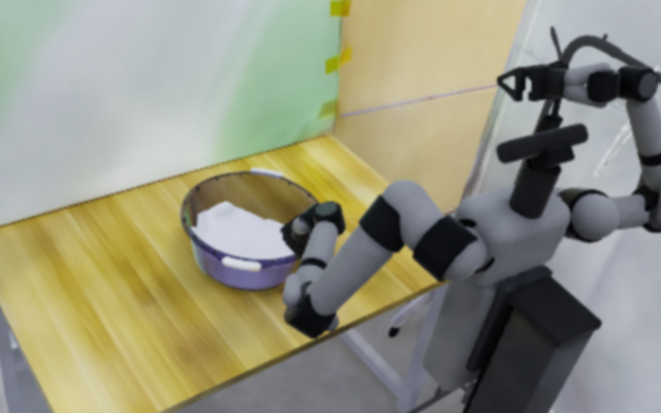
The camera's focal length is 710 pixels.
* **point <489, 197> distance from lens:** 121 cm.
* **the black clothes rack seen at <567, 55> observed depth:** 161 cm.
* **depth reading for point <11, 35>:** 165 cm.
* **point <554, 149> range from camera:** 111 cm.
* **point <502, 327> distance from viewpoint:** 126 cm.
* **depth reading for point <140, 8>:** 183 cm.
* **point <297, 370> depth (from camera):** 255 cm.
